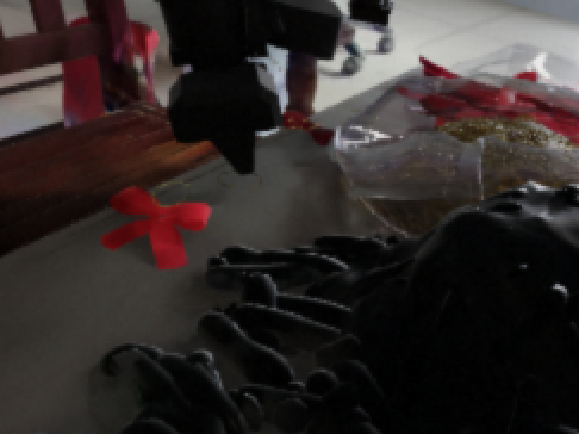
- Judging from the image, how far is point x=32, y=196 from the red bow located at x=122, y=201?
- 580 mm.
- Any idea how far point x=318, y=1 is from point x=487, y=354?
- 277 mm.
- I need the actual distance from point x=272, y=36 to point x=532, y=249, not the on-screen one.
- 222 mm.
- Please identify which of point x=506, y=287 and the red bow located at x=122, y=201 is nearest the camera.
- Point x=506, y=287.
